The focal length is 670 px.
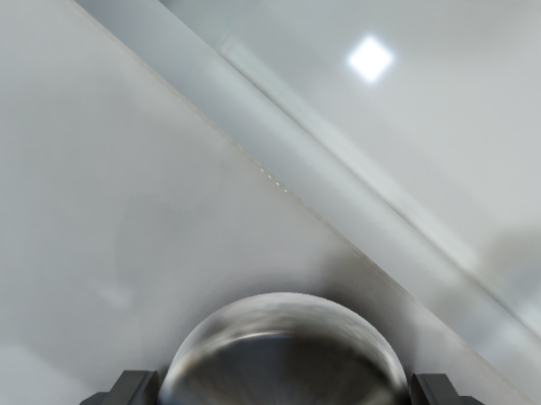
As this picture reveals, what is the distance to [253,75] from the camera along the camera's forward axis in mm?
280

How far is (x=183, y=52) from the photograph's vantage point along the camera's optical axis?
0.676 ft

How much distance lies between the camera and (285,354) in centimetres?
13.1

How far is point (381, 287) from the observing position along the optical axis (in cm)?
15.5

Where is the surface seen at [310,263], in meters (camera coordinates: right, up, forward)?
(0.009, -0.014, 0.155)

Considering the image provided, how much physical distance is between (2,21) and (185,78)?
4.3 centimetres

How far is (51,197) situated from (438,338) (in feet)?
0.313

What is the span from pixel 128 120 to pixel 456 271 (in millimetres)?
172

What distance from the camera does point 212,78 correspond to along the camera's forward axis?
20.5cm

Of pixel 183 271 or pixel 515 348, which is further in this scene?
pixel 515 348

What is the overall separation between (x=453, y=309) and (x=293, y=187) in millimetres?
63

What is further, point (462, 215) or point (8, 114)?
point (462, 215)

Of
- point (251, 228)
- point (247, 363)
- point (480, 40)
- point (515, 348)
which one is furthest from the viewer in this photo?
point (480, 40)

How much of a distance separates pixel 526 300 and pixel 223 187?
0.195 meters

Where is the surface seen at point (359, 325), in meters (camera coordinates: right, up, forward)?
(0.019, -0.026, 0.142)

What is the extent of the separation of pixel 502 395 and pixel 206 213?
0.272 ft

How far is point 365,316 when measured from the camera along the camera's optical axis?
157mm

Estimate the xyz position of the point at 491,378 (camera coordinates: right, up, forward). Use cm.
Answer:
(5.3, -4.2, 15.8)

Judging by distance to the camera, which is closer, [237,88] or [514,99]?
[237,88]

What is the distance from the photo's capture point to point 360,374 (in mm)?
131

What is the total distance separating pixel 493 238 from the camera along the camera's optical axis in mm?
290

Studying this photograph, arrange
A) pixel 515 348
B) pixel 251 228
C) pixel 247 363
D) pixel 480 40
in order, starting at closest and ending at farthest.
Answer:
1. pixel 247 363
2. pixel 251 228
3. pixel 515 348
4. pixel 480 40

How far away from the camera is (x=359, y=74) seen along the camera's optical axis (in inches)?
10.93
